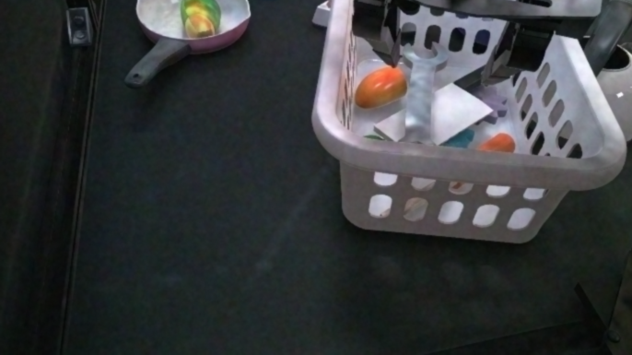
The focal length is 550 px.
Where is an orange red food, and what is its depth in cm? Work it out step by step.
Location: (387, 91)
Edges: (354, 98), (404, 77)
Apparent span = √((404 - 354)² + (98 - 77)²) = 54 px
Real span ≈ 5.0 cm
Depth = focal length · real span / apparent span = 550 · 5.0 / 54 = 50.9 cm
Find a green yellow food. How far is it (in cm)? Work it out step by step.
Location: (193, 12)
Edges: (181, 16), (220, 8)
Apparent span = √((220 - 181)² + (16 - 8)²) = 40 px
Real span ≈ 4.3 cm
Depth = focal length · real span / apparent span = 550 · 4.3 / 40 = 59.1 cm
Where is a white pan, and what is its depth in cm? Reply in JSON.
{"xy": [166, 21], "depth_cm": 60.6}
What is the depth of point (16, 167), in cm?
36.1
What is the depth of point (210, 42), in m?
0.547
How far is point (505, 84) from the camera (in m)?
0.549
